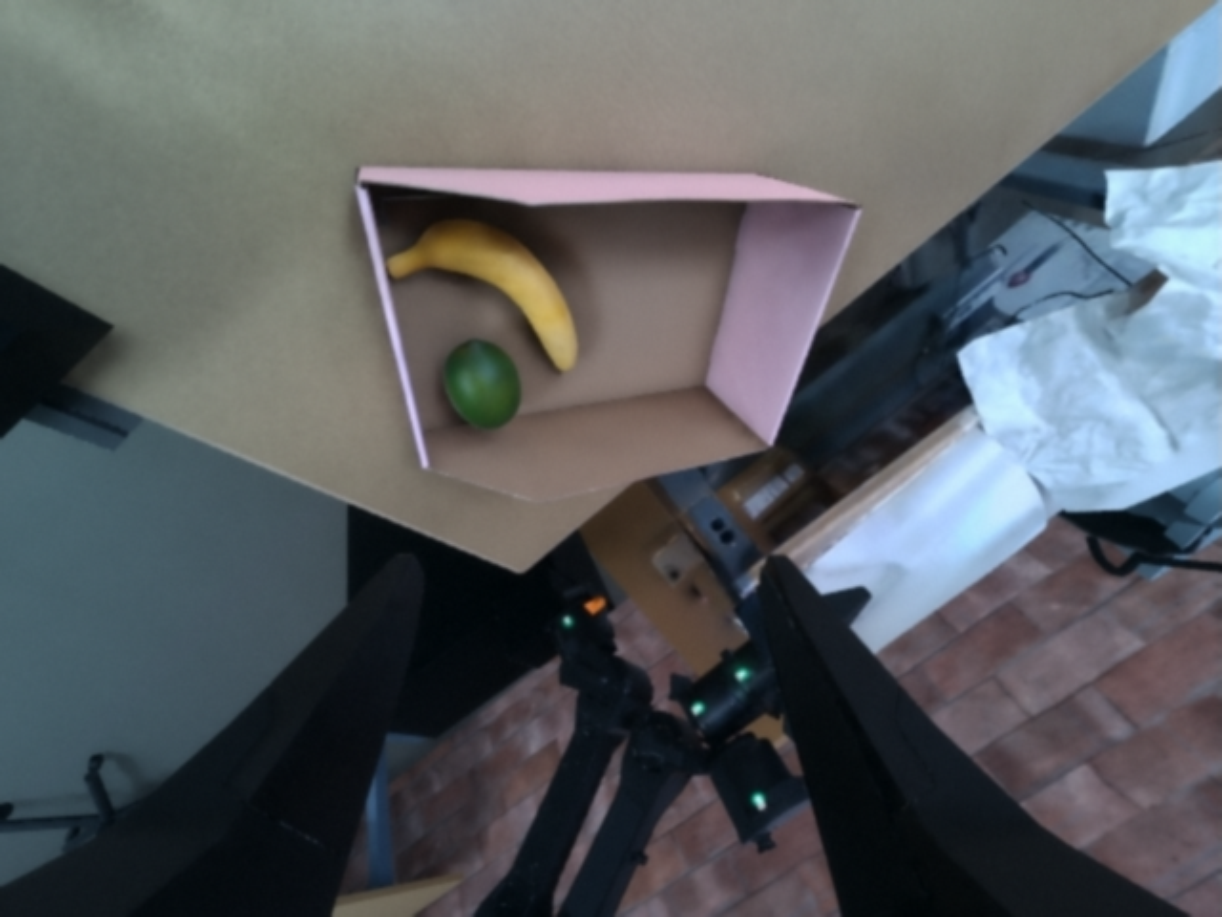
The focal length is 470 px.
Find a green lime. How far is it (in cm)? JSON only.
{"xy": [482, 363], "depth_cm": 34.9}
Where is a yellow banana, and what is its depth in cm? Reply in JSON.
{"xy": [484, 245], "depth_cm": 31.2}
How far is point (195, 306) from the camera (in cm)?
30.3
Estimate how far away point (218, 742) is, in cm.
7.2
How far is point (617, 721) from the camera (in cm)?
49.2
